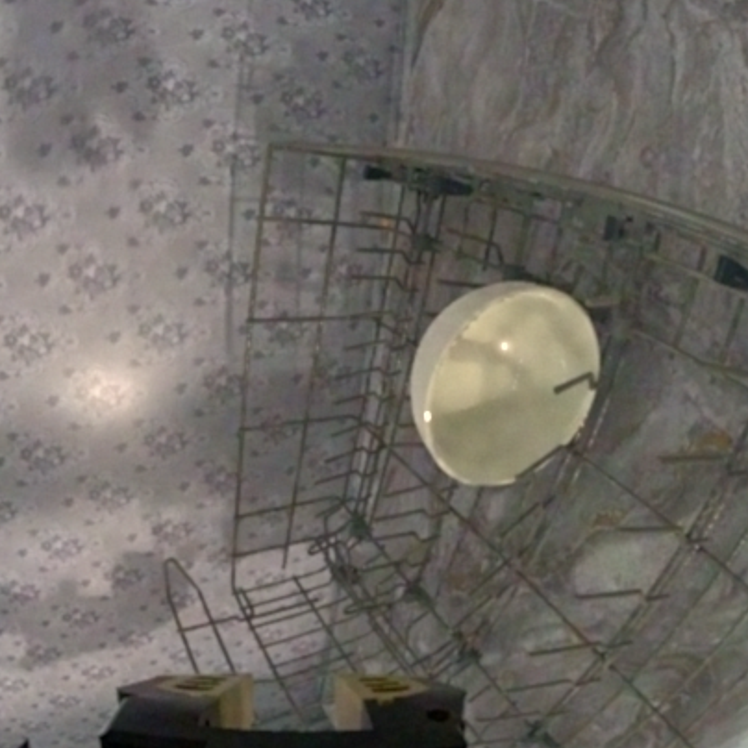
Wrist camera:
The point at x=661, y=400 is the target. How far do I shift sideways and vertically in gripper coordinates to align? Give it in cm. 22.5 centimeters to the right, then 10.9 centimeters up
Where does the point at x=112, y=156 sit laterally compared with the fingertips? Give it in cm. 16.4 centimeters to the left
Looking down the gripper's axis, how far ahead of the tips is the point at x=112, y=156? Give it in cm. 19.1 centimeters
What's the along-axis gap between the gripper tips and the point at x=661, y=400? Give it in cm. 8.7 centimeters
